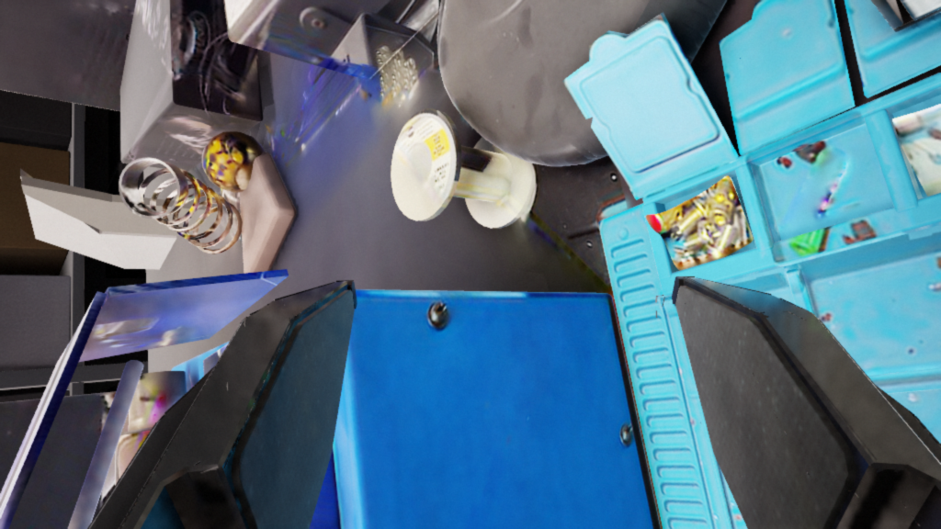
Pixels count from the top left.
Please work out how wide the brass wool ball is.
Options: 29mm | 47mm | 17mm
47mm
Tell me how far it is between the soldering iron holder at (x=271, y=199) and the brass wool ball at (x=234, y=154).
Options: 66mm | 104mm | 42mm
66mm
